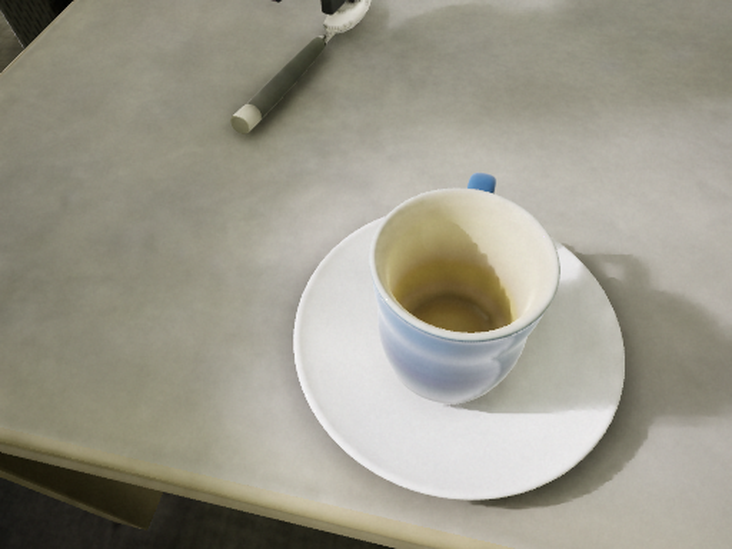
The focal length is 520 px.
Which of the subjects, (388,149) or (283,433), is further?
(388,149)

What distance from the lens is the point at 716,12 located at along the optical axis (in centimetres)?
38.4

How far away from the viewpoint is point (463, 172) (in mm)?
301

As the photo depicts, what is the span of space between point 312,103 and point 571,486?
265mm

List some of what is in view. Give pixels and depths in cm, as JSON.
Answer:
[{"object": "spoon", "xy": [283, 79], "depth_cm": 33.8}, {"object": "mug", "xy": [453, 328], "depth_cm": 22.4}]

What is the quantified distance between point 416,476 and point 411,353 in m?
0.049

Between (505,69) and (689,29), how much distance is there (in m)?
0.143

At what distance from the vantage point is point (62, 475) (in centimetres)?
44.5

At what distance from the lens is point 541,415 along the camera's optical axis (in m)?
0.210

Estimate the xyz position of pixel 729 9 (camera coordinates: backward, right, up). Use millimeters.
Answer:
(-385, 269, 196)

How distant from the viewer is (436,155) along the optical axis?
309 mm

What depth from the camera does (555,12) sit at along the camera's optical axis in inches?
15.41

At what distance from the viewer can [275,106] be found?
0.341 m

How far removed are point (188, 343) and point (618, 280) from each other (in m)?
0.210

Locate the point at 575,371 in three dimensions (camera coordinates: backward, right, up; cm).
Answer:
(-21.9, 8.8, -4.1)

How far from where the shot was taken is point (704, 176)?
292mm

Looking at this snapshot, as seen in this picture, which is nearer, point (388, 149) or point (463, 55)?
point (388, 149)

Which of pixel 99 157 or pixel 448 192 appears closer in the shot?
pixel 448 192
